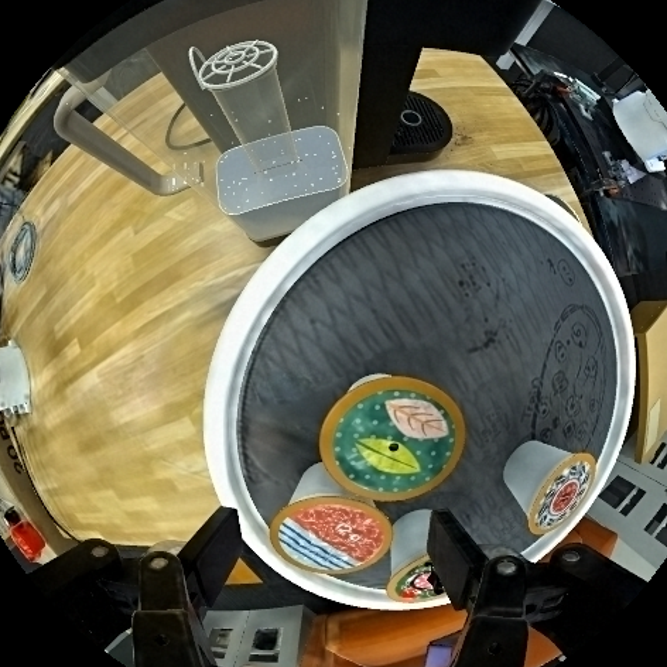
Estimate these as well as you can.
Query: What's the range from the camera to the spot at pixel (454,274) (inches)? Round it. Number only.
Result: 5
Query: Measure the cup at (310,533) to the water tank at (248,64), straight line. I need it in inches. Round it. Number only.
Result: 7
Query: Depth of the spot at pixel (365,146) from the viewer (inches)? Round it. Number only.
Result: 10
Query: what is distance of the cup at (310,533) to the camera
I need it in inches. Round it. Number only.
Result: 3
